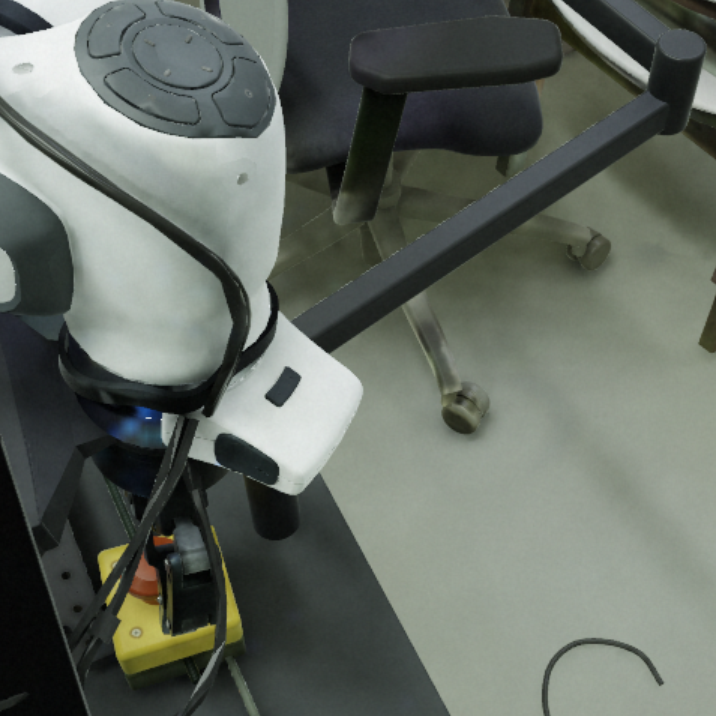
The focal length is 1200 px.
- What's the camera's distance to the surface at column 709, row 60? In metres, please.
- 1.62 m
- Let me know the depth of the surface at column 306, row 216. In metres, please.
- 2.08 m
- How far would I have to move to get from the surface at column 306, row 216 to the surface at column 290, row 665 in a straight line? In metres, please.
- 1.42 m
